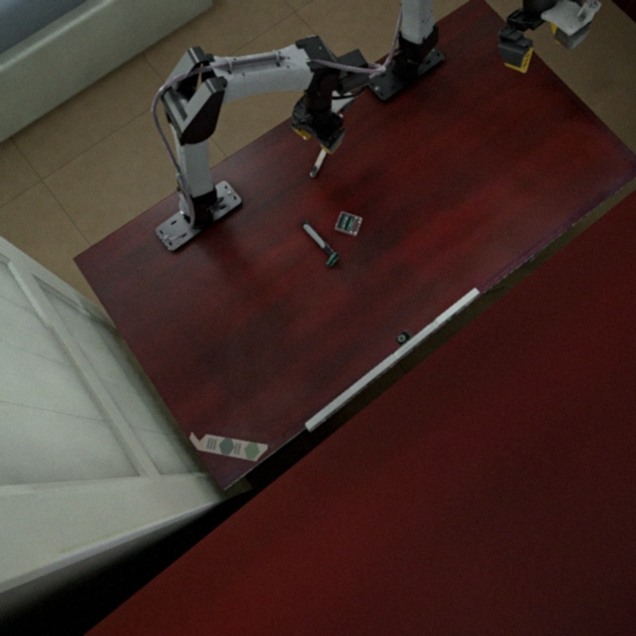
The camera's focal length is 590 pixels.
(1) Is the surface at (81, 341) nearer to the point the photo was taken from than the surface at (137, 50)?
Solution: Yes
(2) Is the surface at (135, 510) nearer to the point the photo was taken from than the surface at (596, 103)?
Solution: Yes
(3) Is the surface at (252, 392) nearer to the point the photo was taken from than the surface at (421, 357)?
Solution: Yes
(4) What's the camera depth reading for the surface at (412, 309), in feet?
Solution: 4.3 feet
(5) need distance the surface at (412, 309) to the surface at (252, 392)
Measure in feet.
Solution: 1.3 feet
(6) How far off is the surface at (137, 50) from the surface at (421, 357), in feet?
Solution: 5.3 feet
